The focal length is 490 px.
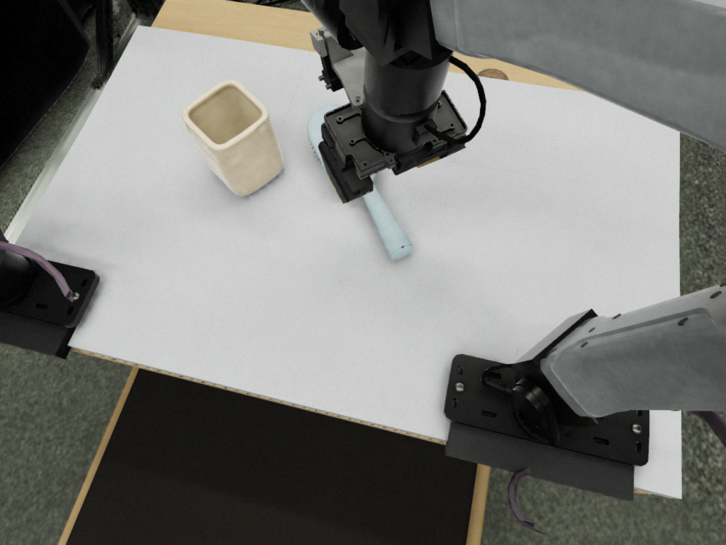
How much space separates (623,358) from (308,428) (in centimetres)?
54.2

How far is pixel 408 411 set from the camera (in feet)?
1.705

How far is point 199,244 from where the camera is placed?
609mm

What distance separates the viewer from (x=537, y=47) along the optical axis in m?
0.200

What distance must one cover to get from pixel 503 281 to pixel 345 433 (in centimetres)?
33.7

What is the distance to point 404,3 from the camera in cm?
23.8

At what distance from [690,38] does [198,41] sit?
742 mm

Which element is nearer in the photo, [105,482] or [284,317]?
[284,317]

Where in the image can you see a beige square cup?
[257, 159]

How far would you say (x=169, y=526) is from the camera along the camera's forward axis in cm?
69.2

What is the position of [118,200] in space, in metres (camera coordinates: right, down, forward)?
(-0.318, -0.094, 0.639)

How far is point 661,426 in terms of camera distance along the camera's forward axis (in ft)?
1.649

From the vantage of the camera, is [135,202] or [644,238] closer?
[644,238]

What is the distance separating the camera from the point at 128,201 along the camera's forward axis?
63.8cm

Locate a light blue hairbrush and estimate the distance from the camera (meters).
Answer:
(389, 237), 0.571 meters

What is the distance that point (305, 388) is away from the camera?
53.4 cm

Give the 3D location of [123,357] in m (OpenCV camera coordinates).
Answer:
(-0.271, 0.096, 0.556)

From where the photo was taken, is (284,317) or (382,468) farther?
(382,468)

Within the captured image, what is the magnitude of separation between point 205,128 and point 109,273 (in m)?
0.212
